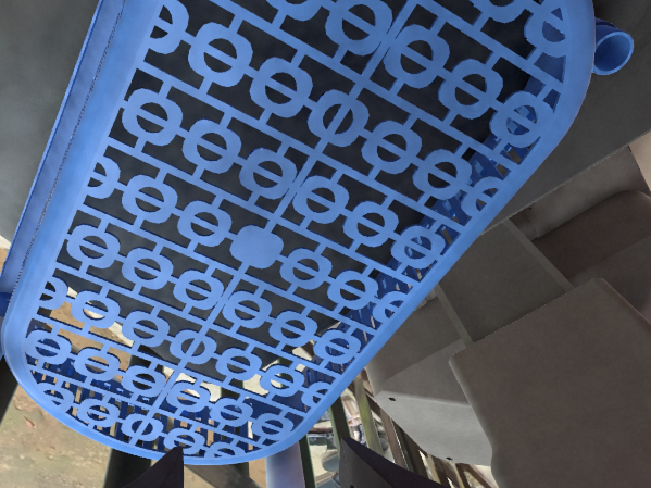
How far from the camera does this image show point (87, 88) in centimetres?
23.9

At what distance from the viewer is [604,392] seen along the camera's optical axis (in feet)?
1.57

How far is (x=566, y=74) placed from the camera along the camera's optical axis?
21.6 centimetres

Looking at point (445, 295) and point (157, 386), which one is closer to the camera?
point (157, 386)

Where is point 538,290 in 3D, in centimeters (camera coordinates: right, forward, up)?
(21.6, 60.9, -4.9)

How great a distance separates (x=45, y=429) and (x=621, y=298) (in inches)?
69.74

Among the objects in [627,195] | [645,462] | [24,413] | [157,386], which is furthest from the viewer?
[24,413]

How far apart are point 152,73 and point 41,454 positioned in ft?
6.50

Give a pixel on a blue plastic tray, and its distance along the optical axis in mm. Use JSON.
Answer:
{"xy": [49, 209], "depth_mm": 211}

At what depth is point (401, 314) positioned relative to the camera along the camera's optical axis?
0.26 m

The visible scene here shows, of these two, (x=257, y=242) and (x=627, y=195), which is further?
(x=627, y=195)

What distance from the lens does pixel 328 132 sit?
0.691 feet

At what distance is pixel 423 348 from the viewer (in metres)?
0.85

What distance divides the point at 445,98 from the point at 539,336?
396 millimetres

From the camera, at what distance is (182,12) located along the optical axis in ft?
0.59

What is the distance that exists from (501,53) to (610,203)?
0.72 metres

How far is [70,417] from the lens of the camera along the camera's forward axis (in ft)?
0.88

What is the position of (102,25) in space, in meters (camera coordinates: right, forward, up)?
(-0.100, 0.227, 0.098)
